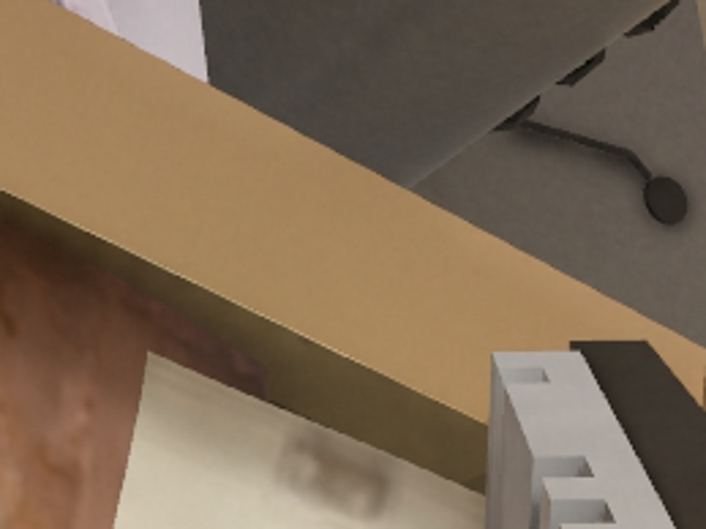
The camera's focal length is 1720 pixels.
Checking: how far is the spot at pixel (x=595, y=244) from my camera right now in centimetres? A rough figure will do. Answer in a sentence.
=> The spot at pixel (x=595, y=244) appears at a camera distance of 94 cm.
which one closer to camera, the spot at pixel (x=603, y=312) or the spot at pixel (x=611, y=197)? Answer in a sentence.
=> Of the spot at pixel (x=603, y=312) and the spot at pixel (x=611, y=197), nearest the camera position is the spot at pixel (x=603, y=312).
Estimate how far from the lens the spot at pixel (x=652, y=66) is. In centimetres, please. A rough figure will do. Answer in a sentence.
=> The camera is separated from the spot at pixel (x=652, y=66) by 101 cm.
